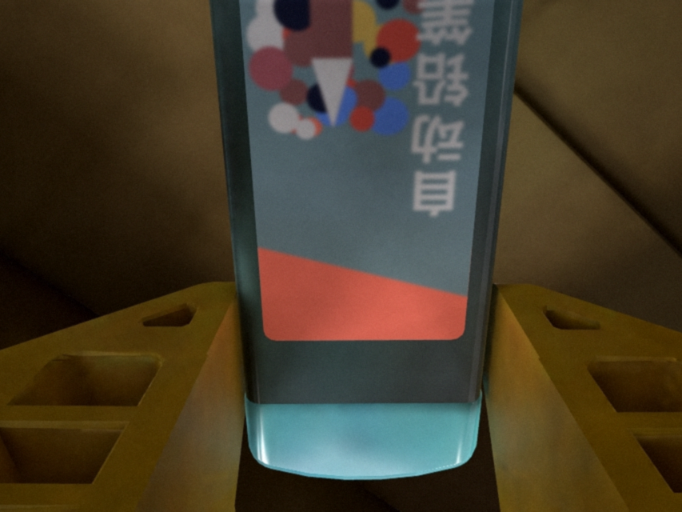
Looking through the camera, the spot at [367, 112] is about 7.7 centimeters away.
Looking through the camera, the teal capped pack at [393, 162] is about 8.0 centimeters away.
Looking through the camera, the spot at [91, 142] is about 20.8 centimeters away.
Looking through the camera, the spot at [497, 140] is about 7.9 centimeters away.
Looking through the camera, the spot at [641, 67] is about 18.7 centimeters away.
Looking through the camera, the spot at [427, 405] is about 9.7 centimeters away.
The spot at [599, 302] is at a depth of 22.5 centimeters.
